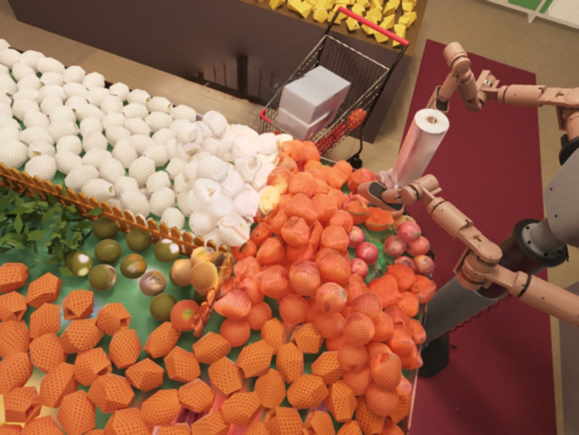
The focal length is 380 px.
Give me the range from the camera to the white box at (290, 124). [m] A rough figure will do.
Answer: Approximately 2.3m
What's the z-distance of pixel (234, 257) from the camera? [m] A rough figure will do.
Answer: Approximately 1.2m
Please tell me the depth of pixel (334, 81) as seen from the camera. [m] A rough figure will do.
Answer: Approximately 2.3m
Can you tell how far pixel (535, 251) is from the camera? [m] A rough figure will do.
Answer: Approximately 1.2m
